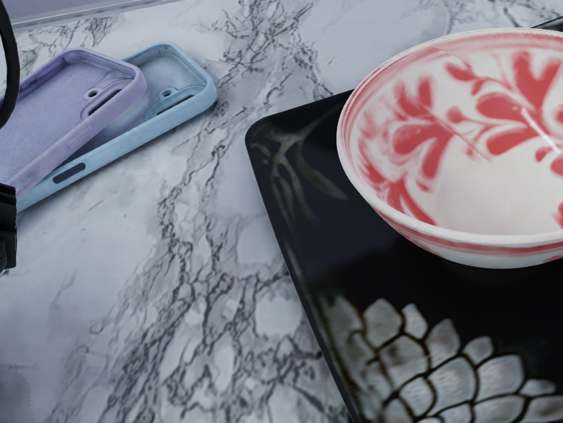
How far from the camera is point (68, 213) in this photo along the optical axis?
35.9 cm

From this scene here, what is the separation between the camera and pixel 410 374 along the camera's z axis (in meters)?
0.239

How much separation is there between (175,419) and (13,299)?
0.114 m

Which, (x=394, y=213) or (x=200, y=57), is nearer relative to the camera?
(x=394, y=213)

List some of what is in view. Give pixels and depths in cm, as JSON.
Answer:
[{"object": "lavender phone case", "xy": [42, 137], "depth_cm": 38.4}]

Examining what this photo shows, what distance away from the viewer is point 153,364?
0.924 feet

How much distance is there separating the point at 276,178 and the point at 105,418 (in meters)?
0.127

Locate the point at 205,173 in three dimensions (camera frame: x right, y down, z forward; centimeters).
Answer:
(-4.0, -2.0, 35.9)

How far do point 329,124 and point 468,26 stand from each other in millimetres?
130

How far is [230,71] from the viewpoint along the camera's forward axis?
421 millimetres

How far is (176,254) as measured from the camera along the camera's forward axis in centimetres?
32.2

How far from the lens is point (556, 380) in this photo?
8.81 inches

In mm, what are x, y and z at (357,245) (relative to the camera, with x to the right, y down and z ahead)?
(32, 14, 289)

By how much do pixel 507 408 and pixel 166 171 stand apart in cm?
21.9

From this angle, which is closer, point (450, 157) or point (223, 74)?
point (450, 157)

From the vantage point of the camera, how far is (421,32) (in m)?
0.409

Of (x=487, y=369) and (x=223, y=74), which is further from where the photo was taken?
(x=223, y=74)

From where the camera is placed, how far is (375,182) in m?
0.264
